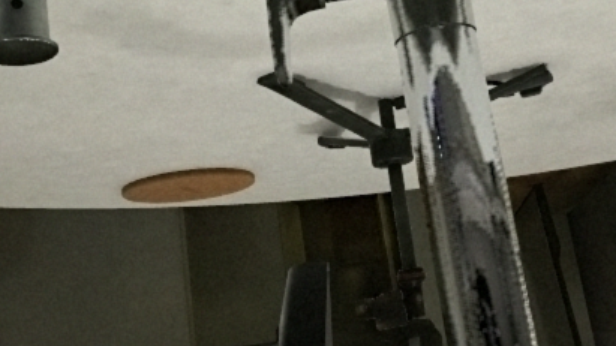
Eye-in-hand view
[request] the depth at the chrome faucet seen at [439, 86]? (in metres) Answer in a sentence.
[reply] Measured from the camera, the chrome faucet seen at [439, 86] is 0.373 m away.
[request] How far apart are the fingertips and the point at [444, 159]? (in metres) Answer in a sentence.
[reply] From the fingertips, the distance to the point at [444, 159] comes to 0.198 m.
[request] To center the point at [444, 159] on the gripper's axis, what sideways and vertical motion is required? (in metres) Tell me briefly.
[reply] It's 0.012 m right and 0.035 m down.
